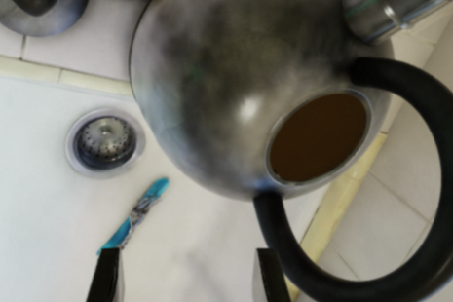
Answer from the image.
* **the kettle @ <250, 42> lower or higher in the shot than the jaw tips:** Higher
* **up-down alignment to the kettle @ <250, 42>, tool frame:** 4.9 cm up
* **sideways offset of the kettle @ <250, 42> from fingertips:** 3.6 cm to the right
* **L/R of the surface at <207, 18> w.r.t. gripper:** Right
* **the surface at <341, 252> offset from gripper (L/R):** 19.1 cm to the right
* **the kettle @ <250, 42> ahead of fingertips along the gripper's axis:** 12.1 cm
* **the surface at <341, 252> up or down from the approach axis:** Down
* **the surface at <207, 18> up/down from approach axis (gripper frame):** 5.8 cm up
